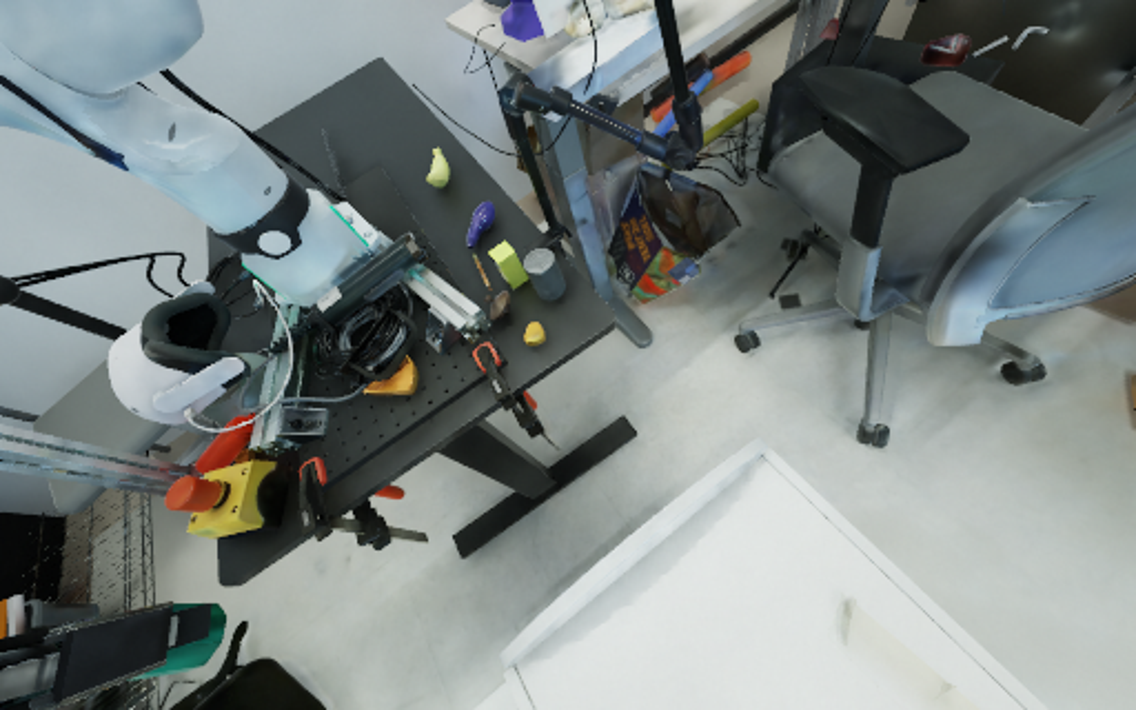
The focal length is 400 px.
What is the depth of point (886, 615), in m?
0.248
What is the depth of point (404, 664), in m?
1.038
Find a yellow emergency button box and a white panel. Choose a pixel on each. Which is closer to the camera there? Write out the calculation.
Yellow emergency button box: pixel (229, 498), depth ≈ 47.4 cm
White panel: pixel (684, 502), depth ≈ 26.1 cm
Comparison: 26.1 < 47.4
Answer: white panel
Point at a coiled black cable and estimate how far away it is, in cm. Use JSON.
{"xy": [333, 347], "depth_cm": 57.9}
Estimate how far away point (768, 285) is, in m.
1.296
